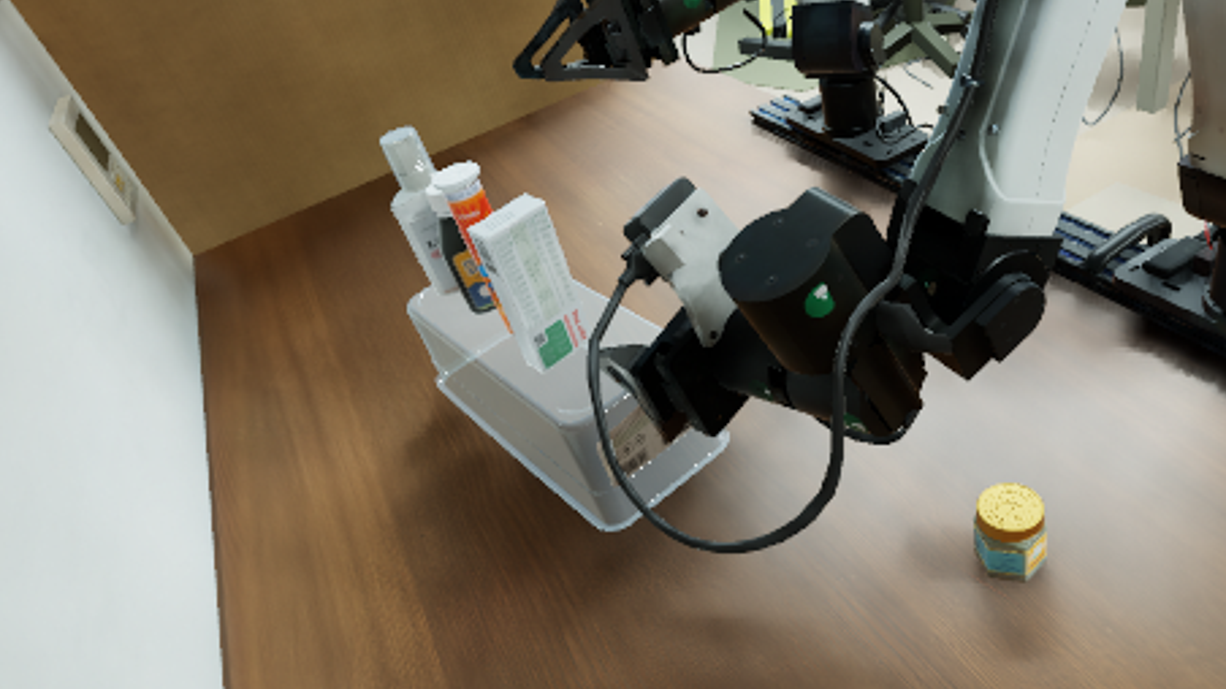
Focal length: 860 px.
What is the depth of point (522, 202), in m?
0.594
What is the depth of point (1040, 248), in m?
0.422
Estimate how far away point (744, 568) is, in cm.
59.4
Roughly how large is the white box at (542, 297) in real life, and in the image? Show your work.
True span ≈ 12.4 cm
Edge pixels: (502, 207), (569, 357)
Span in the image = √((569 − 502)² + (357 − 207)²) = 164 px
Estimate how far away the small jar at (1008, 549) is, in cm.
51.4
